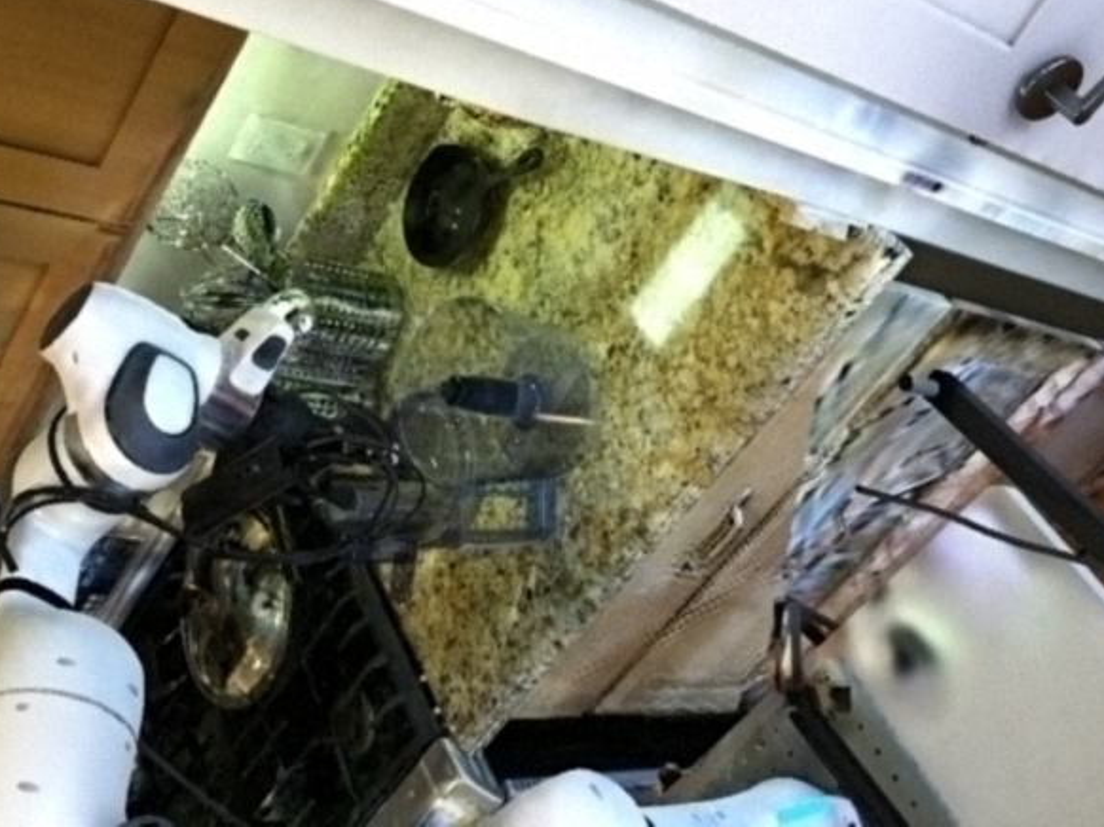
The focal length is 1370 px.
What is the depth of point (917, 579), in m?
1.206
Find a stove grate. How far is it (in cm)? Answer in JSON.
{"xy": [361, 585], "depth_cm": 173.4}
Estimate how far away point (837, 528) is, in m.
1.553
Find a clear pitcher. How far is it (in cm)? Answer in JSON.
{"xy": [560, 370], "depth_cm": 144.2}
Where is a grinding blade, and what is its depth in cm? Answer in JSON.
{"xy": [456, 395], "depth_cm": 145.8}
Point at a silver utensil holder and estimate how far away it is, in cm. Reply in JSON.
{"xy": [384, 329], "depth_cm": 177.2}
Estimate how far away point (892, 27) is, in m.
1.044
